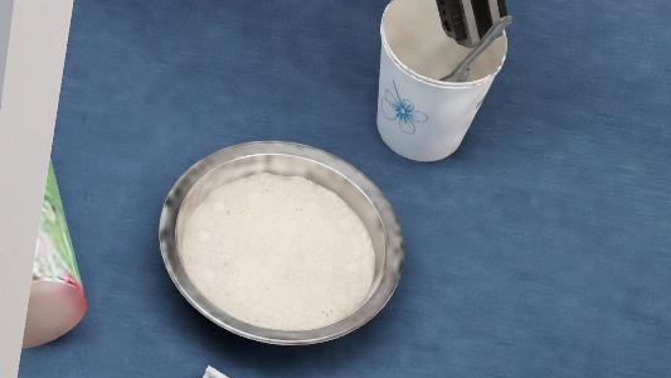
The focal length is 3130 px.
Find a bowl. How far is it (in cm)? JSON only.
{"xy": [280, 203], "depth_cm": 176.1}
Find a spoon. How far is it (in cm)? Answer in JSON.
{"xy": [461, 73], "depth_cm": 179.2}
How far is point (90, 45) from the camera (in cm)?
183.6
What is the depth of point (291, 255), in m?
1.740
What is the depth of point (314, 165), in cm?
176.8
